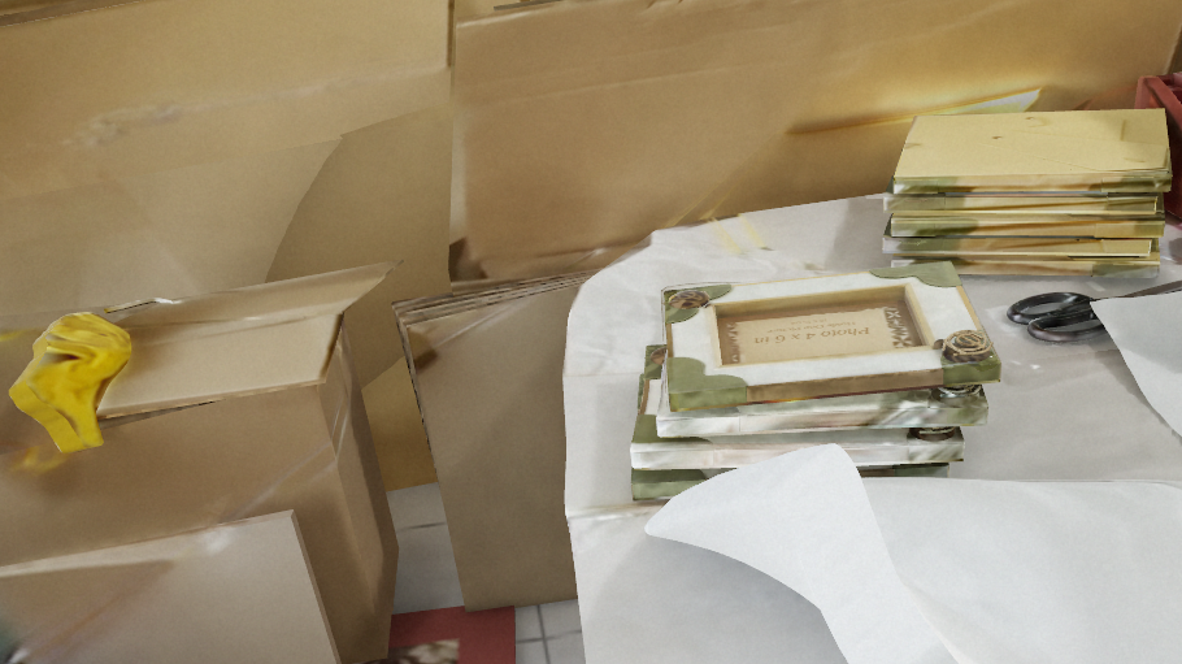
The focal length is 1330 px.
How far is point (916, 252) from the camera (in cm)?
127.2
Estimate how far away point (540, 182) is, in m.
1.455
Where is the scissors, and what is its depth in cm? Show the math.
Pixel: (1060, 316)
Endpoints: (1006, 311), (1090, 320)
Apparent span = √((1090 - 1006)² + (320 - 311)²) = 84 px
Actual span ≈ 7.0 cm
Distance from the camera = focal length · actual span / apparent span = 1330 · 7.0 / 84 = 110.8 cm
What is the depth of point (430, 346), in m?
1.540
